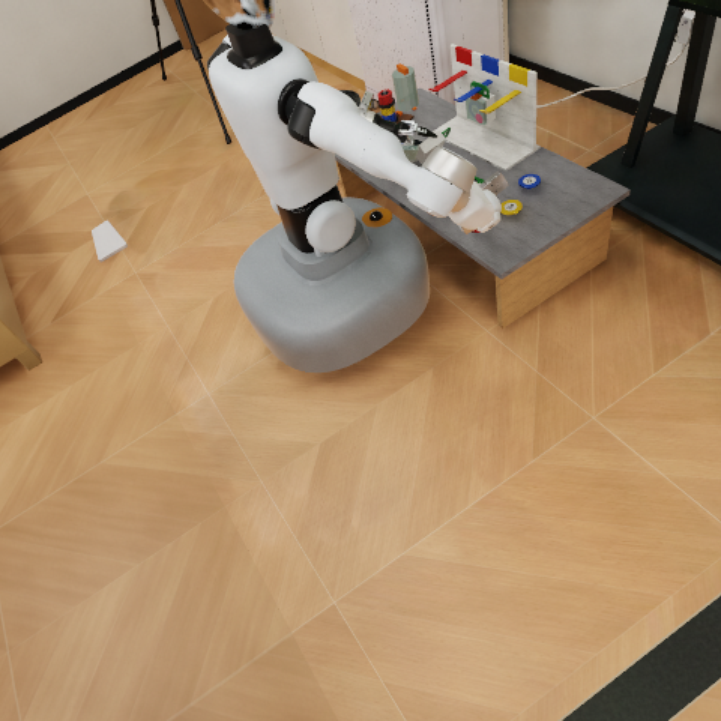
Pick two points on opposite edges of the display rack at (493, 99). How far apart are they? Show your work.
Actual size ≈ 28.7 cm
Endpoints: (467, 152), (512, 63)
Size in the image = √((512 − 467)² + (152 − 63)²) = 100 px
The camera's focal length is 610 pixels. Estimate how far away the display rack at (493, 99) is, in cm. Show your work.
Distance from the camera = focal length × actual size / size in the image = 610 × 28.7 / 100 = 175.1 cm
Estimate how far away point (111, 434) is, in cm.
198.4
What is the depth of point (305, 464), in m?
1.71
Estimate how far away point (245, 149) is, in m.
1.52
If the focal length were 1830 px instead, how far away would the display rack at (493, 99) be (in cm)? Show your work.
Distance from the camera = focal length × actual size / size in the image = 1830 × 28.7 / 100 = 525.2 cm
